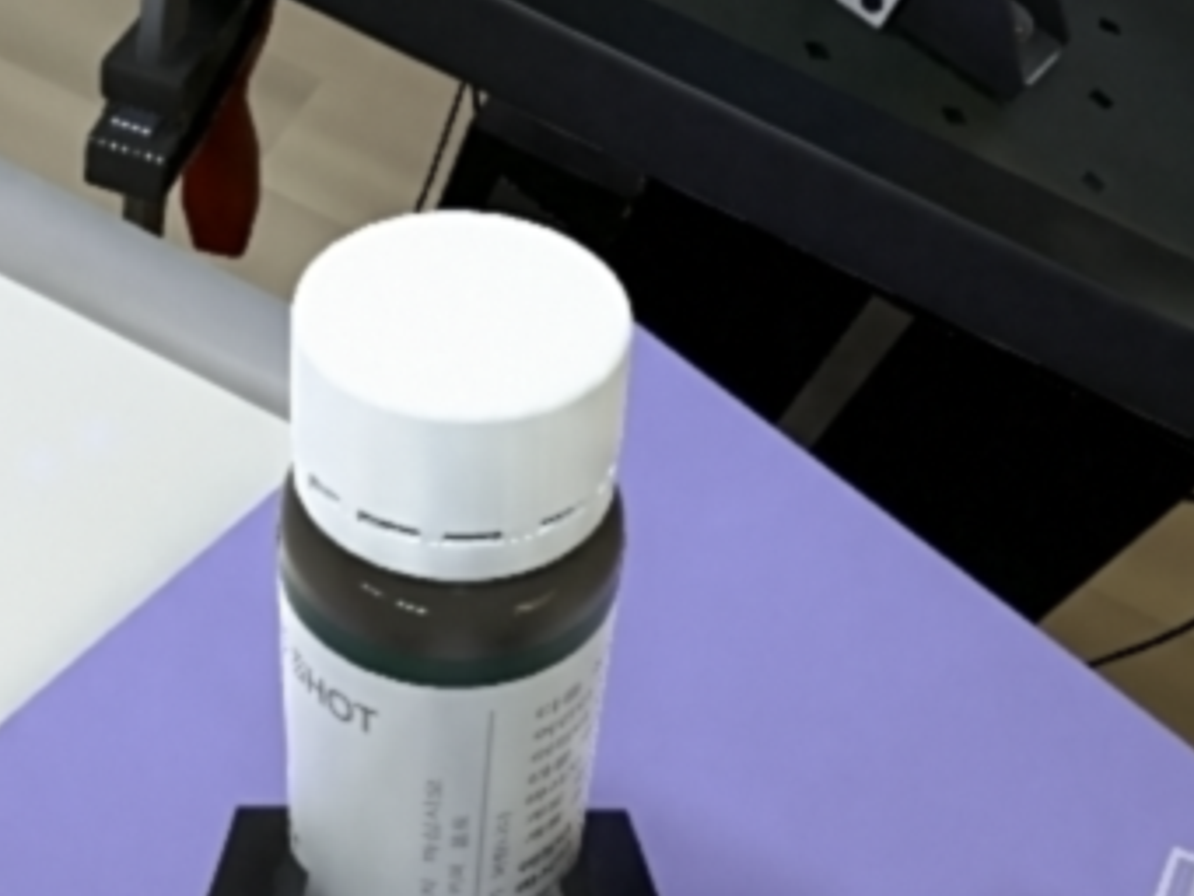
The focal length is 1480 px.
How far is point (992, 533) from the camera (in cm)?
42.0
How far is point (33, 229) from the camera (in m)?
0.290
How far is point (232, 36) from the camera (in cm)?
38.0
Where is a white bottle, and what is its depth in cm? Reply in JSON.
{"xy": [421, 827], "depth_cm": 10.2}
